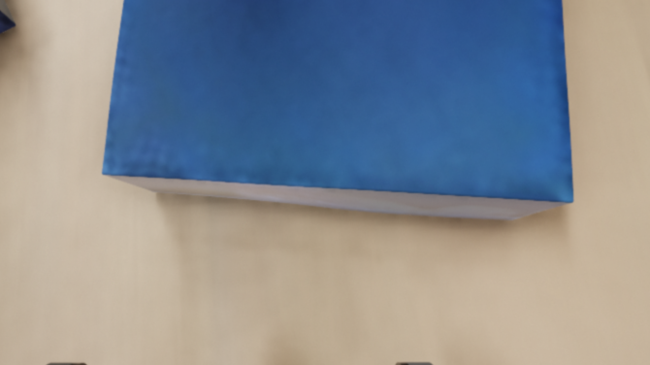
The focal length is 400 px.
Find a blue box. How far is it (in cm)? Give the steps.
Location: (340, 102)
Edges: (112, 80), (565, 57)
Size in pixels = sqrt((565 - 112)^2 + (80 - 57)^2) = 454 px
Real size ≈ 15.5 cm
Depth = focal length * real size / size in pixels = 400 * 15.5 / 454 = 13.7 cm
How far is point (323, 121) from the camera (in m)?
0.134
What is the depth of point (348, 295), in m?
0.162
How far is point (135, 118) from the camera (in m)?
0.144
